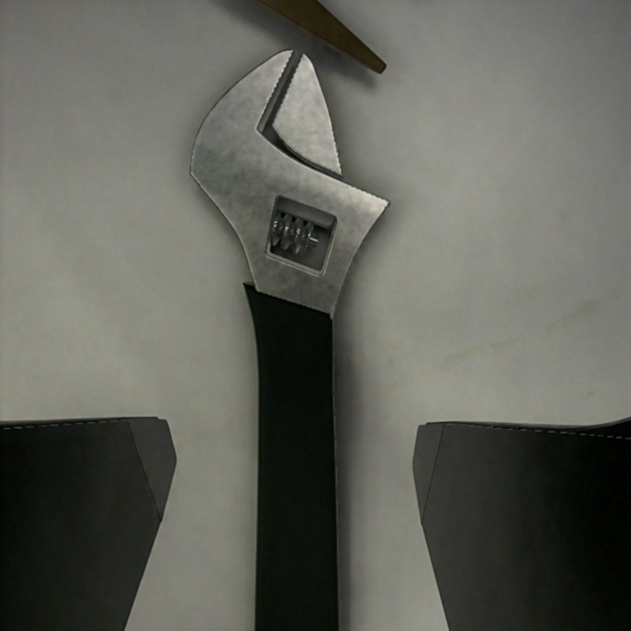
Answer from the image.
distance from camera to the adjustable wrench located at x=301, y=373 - 15 centimeters
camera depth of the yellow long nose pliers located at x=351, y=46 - 13 centimeters
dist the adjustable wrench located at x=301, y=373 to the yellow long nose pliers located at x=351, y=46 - 8 centimeters
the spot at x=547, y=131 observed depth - 15 centimeters
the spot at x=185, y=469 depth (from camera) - 16 centimeters
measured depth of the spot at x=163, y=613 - 17 centimeters
